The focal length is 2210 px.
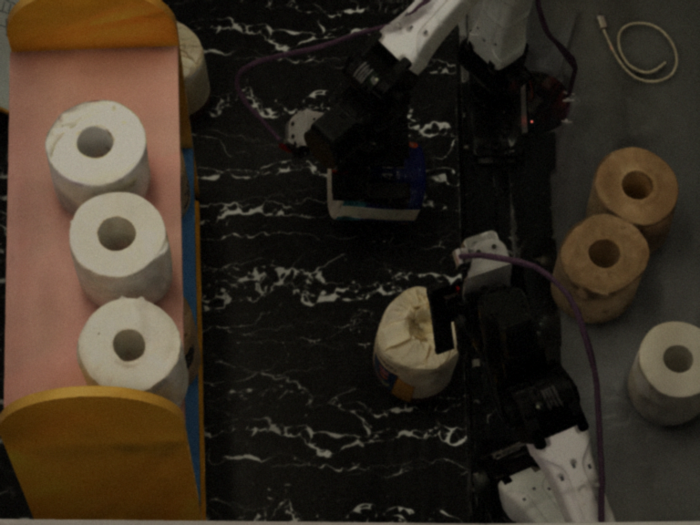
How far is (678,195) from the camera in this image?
9.916ft

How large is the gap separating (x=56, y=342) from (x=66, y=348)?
14mm

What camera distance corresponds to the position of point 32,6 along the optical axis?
8.371 ft

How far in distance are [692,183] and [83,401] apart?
105.9cm

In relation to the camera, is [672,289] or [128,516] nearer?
[128,516]

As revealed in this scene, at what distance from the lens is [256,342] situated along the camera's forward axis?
2927 mm

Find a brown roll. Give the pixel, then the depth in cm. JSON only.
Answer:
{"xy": [621, 174], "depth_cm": 292.1}

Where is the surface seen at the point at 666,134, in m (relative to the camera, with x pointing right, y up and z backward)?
(0.438, 0.177, -3.062)

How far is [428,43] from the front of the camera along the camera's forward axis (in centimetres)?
268.4

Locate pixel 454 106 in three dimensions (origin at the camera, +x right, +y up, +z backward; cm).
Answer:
(14.5, 21.7, -307.9)

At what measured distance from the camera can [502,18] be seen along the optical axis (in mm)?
2827

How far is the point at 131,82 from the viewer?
2.625m

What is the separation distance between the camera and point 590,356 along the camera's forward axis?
2.425 metres

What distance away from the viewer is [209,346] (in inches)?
115.09

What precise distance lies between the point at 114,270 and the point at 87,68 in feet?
1.079

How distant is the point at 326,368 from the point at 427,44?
1.577ft

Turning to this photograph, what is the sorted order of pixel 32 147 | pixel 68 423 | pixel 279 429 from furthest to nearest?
pixel 279 429
pixel 32 147
pixel 68 423

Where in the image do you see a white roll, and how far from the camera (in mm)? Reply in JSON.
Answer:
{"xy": [84, 146], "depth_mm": 2516}

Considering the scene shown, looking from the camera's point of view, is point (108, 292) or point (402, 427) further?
point (402, 427)
